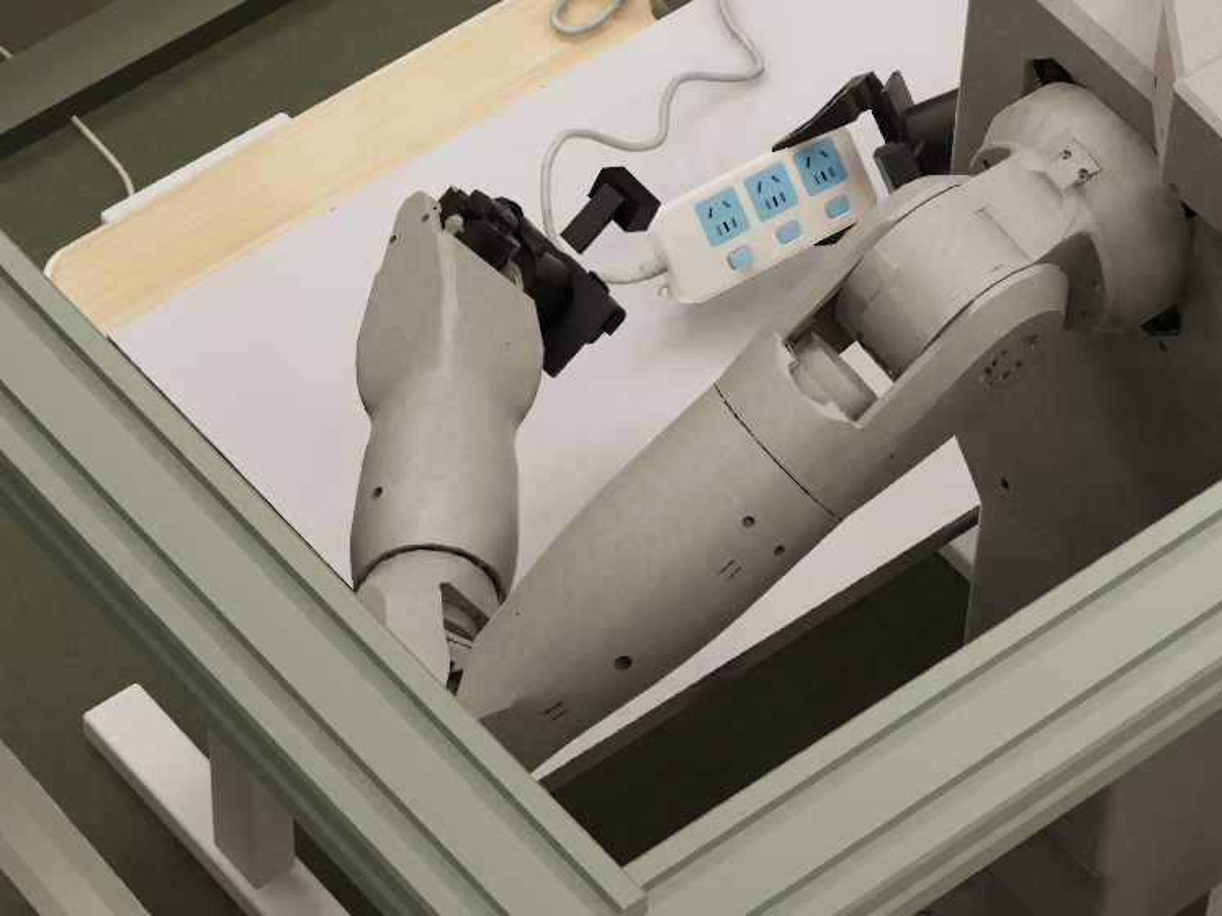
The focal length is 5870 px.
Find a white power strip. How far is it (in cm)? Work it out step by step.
Pixel: (786, 185)
Endpoints: (645, 273), (862, 160)
Size in pixels = √((862 - 645)² + (273 - 160)²) = 245 px
True size ≈ 18.2 cm
Depth = focal length · true size / size in pixels = 5870 · 18.2 / 245 = 436.1 cm
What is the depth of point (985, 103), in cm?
362.4
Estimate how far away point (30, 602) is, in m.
4.881
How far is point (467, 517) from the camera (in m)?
3.652
